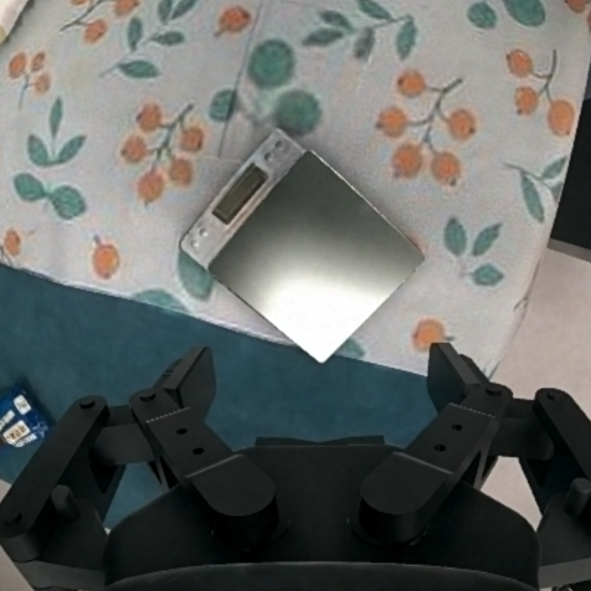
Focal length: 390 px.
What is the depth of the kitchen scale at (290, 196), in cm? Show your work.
True size ≈ 12.4 cm
Opposite edges: (225, 182), (376, 311)
Size in the image = √((376 − 225)² + (311 − 182)²) = 199 px
Depth = focal length × true size ÷ size in the image = 390 × 12.4 ÷ 199 = 24.3 cm
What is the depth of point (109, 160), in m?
0.23
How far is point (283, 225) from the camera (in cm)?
22.8
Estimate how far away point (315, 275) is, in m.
0.24
